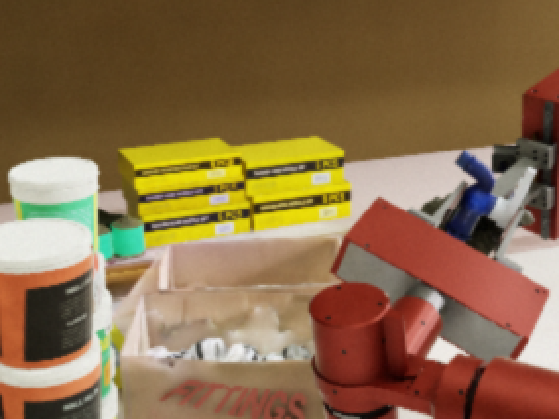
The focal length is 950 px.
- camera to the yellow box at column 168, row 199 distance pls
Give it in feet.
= 5
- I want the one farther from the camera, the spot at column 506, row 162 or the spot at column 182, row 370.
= spot at column 182, row 370
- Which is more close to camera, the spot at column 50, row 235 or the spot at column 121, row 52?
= spot at column 50, row 235
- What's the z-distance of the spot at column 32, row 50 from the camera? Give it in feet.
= 6
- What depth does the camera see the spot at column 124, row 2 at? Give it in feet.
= 6
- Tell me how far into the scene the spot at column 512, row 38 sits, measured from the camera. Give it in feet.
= 7
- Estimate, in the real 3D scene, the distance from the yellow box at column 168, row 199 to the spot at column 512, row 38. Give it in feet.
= 3
